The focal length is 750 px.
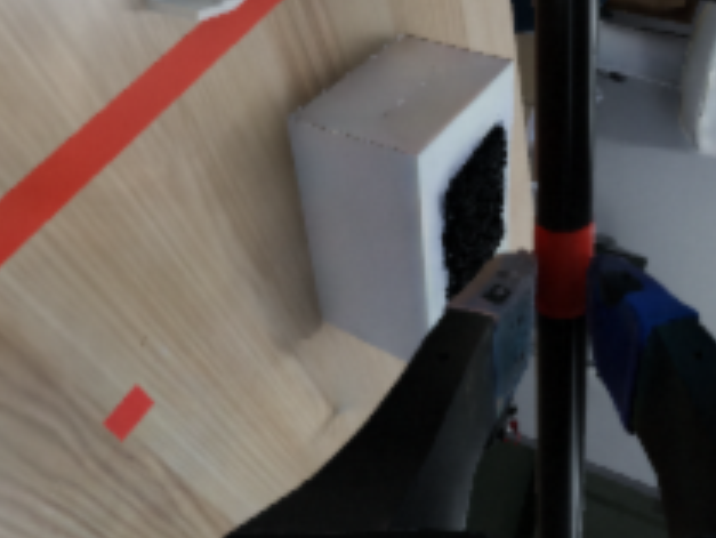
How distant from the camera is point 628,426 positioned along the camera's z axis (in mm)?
138

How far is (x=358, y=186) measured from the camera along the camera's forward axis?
0.391 m

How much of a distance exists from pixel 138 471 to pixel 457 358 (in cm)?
30.7

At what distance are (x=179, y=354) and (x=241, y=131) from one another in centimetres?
10.8

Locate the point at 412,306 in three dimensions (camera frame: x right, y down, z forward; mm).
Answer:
(35, 19, 425)

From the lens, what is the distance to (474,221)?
0.424 metres

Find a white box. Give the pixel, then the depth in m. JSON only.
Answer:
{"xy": [375, 286], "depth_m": 0.434}

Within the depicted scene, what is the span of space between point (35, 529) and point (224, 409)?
0.102 metres

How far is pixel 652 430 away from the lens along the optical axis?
129 millimetres

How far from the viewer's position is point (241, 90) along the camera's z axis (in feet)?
1.183

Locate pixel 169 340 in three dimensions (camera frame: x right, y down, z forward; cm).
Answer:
(-7.8, 2.9, 38.4)

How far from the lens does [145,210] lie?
0.342 m

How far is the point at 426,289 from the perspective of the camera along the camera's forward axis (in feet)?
1.344

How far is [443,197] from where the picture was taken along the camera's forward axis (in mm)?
392
